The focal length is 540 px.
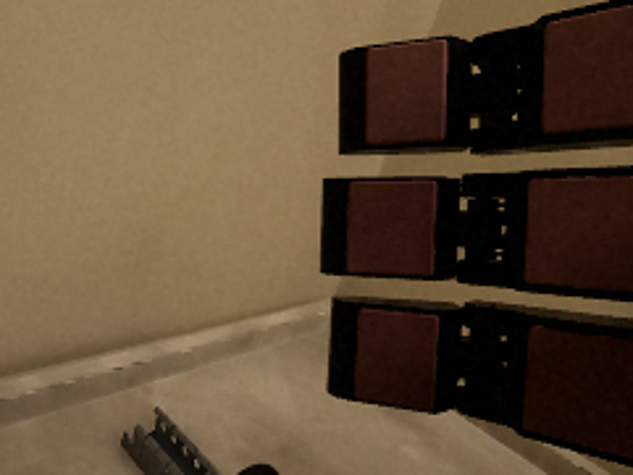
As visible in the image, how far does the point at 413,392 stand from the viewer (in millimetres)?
142

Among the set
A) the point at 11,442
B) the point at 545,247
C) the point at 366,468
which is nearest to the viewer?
the point at 545,247

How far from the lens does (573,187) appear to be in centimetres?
13.3

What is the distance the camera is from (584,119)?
0.13 metres

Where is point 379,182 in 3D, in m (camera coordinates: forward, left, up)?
(0.144, -0.014, 0.014)

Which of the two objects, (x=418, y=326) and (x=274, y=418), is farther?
(x=274, y=418)

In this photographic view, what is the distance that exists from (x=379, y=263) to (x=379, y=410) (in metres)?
0.33

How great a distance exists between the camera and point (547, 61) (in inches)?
5.18

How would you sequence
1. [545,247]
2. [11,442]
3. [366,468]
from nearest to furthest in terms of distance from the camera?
[545,247]
[11,442]
[366,468]

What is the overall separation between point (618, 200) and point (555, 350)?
0.03 meters

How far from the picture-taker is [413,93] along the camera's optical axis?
0.14m

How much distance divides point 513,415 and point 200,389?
0.28m

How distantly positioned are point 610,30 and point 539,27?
14 millimetres

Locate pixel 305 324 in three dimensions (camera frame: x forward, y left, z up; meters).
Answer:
(0.507, 0.015, -0.080)

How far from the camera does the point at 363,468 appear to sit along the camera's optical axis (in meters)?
0.37

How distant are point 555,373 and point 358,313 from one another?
43 mm

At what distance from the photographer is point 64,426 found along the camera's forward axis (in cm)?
30.1

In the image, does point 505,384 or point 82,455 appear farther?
point 82,455

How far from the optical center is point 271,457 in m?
0.35

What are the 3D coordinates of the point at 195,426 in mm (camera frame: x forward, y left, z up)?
(346, 81, -125)

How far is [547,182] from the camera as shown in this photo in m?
0.14

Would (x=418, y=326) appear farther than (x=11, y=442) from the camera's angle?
No

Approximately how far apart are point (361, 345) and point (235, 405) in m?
0.27
